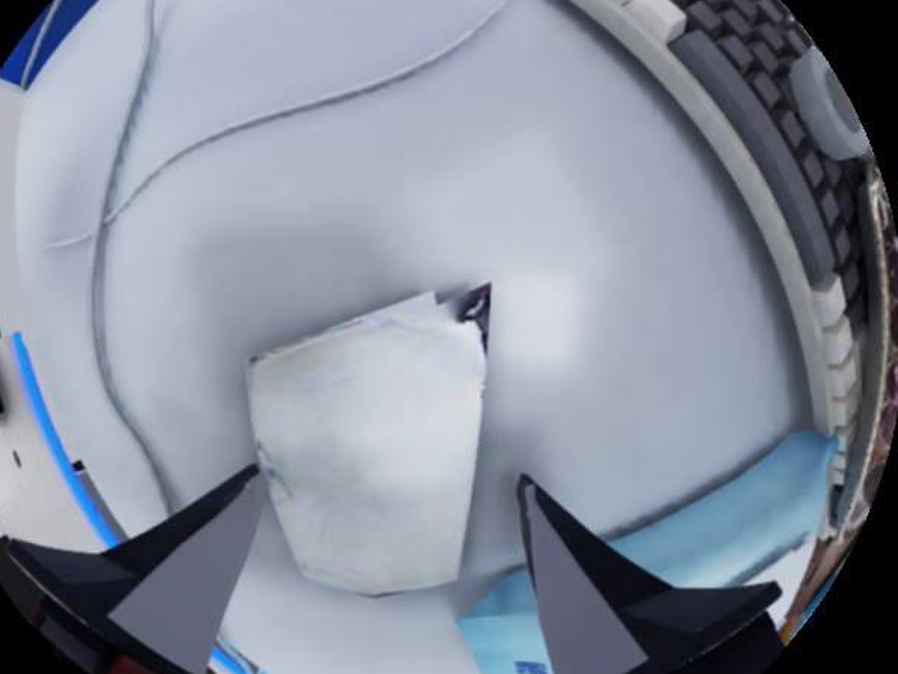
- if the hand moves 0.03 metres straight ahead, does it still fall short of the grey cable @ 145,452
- No.
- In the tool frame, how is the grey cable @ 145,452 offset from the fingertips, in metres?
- 0.117 metres to the left, 0.013 metres down, 0.011 metres forward.
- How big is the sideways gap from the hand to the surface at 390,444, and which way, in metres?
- 0.002 metres to the right.
